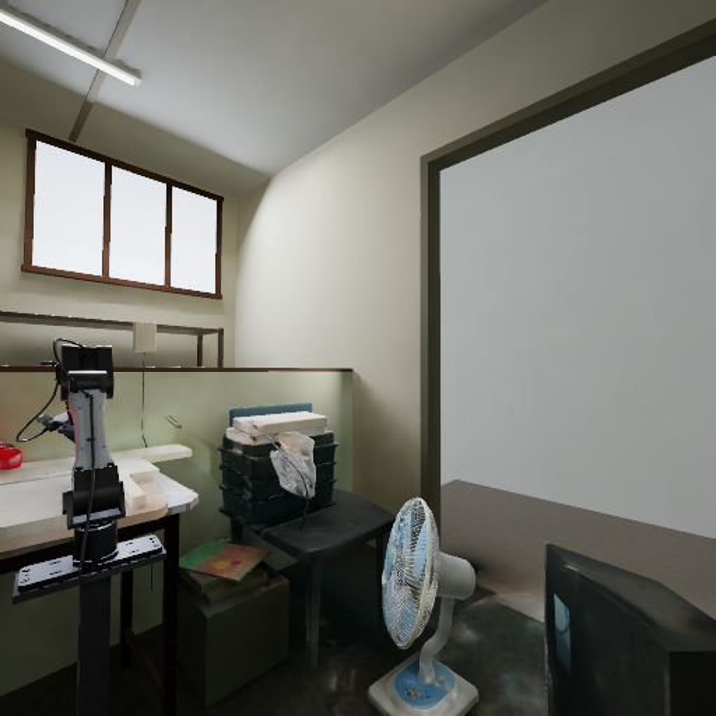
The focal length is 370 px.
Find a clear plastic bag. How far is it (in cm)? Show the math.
Position in the image: (288, 481)
Edge pixels: (292, 432), (292, 493)
Apparent span = 493 - 432 = 61 px
Actual span: about 21.7 cm
Distance from the camera = focal length * actual span / apparent span = 370 * 21.7 / 61 = 131.6 cm
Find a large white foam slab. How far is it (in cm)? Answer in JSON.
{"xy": [132, 466], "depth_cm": 113.3}
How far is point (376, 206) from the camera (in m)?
2.149
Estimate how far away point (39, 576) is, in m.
0.591
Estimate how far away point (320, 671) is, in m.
1.231
